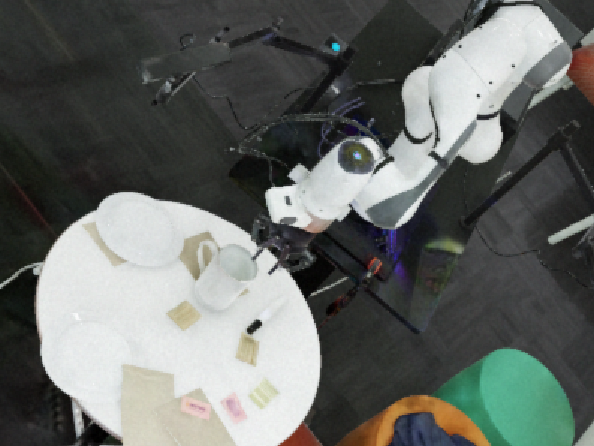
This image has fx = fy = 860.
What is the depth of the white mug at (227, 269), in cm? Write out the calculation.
True size ≈ 14.0 cm
Opposite edges: (224, 309), (229, 244)
Size in pixels = √((229 − 224)² + (309 − 244)²) = 65 px
Distance = focal length × true size / size in pixels = 860 × 14.0 / 65 = 185.2 cm
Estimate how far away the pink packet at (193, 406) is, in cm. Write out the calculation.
True size ≈ 5.7 cm
Opposite edges: (181, 402), (209, 412)
Size in pixels = √((209 − 181)² + (412 − 402)²) = 30 px
Distance = focal length × true size / size in pixels = 860 × 5.7 / 30 = 163.4 cm
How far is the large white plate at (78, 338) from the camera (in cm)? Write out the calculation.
True size ≈ 16.1 cm
Opposite edges: (51, 325), (122, 379)
Size in pixels = √((122 − 51)² + (379 − 325)²) = 89 px
Distance = focal length × true size / size in pixels = 860 × 16.1 / 89 = 155.6 cm
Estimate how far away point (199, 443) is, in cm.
161.3
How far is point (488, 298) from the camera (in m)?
3.546
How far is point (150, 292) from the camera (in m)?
1.732
